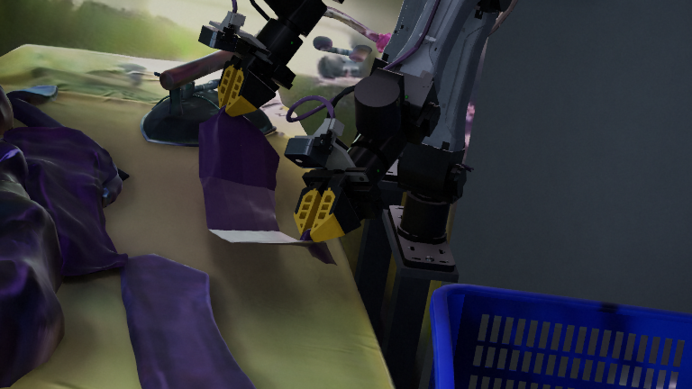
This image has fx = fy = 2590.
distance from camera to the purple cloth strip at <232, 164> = 353cm.
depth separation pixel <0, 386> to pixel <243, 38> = 59cm.
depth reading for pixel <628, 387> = 351cm.
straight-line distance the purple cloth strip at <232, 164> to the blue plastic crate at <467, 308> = 38cm.
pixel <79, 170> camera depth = 357cm.
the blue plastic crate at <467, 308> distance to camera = 346cm.
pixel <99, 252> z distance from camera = 337cm.
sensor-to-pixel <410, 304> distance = 359cm.
